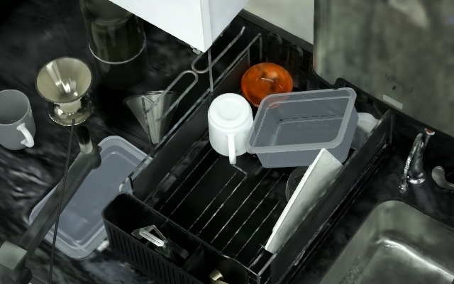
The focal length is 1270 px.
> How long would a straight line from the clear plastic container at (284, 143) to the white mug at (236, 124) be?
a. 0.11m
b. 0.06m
a. 0.11m
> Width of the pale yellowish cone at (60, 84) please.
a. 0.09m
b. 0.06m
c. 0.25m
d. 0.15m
a. 0.09m
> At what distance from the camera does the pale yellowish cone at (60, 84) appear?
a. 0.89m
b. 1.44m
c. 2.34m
c. 2.34m
